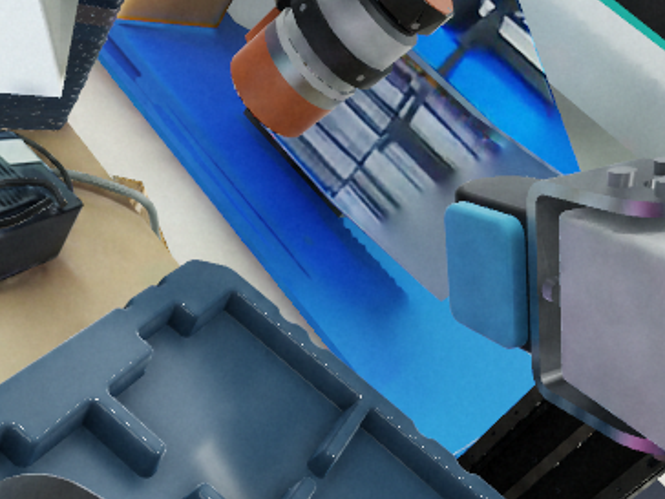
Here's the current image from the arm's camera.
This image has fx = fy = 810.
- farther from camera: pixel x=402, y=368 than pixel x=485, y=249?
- yes
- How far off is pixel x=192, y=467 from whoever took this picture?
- 0.31 metres
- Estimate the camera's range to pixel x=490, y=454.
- 0.93 metres
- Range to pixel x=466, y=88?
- 1.59 metres
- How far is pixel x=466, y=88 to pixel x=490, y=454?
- 0.86 metres
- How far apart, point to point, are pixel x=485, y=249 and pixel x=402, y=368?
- 1.77 metres
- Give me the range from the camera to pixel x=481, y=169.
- 1.75 metres
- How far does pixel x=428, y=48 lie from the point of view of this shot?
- 1.63 metres
